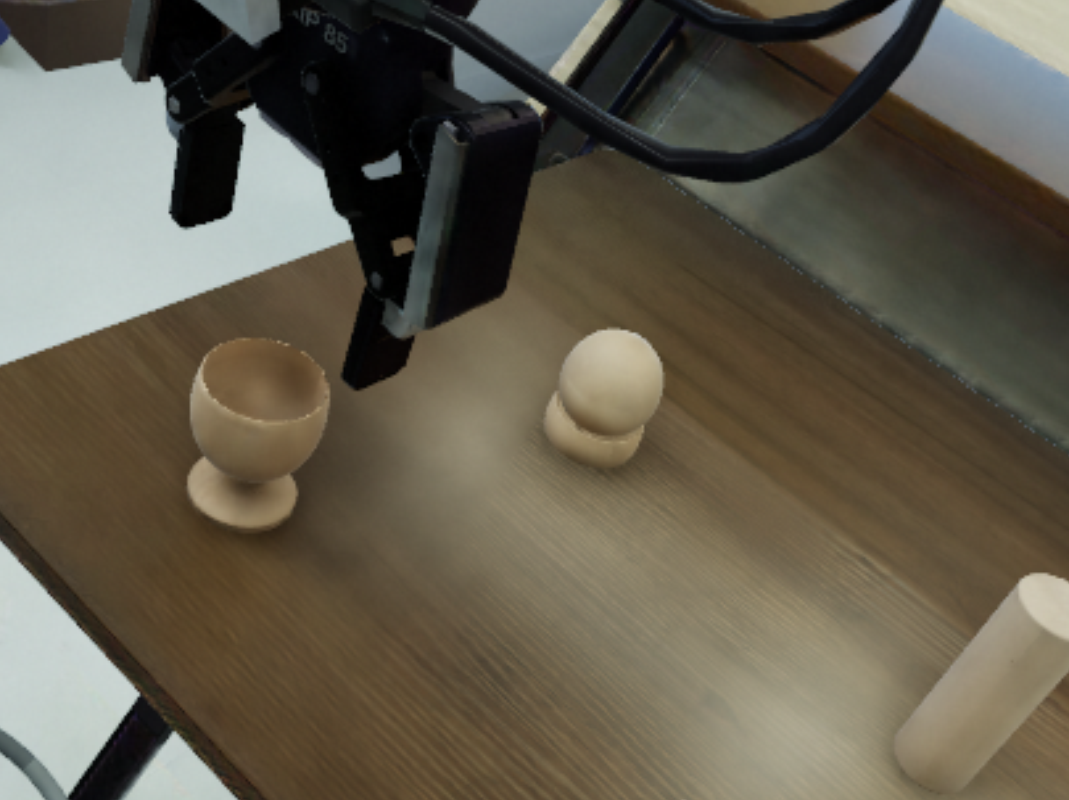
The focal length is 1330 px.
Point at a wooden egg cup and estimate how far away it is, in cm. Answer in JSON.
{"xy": [254, 402], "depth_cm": 48.7}
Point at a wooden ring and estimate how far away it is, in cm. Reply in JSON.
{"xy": [608, 455], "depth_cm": 55.9}
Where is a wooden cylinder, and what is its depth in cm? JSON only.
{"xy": [999, 695], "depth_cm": 44.6}
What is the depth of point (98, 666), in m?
1.266
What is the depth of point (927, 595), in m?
0.562
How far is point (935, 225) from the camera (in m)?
0.714
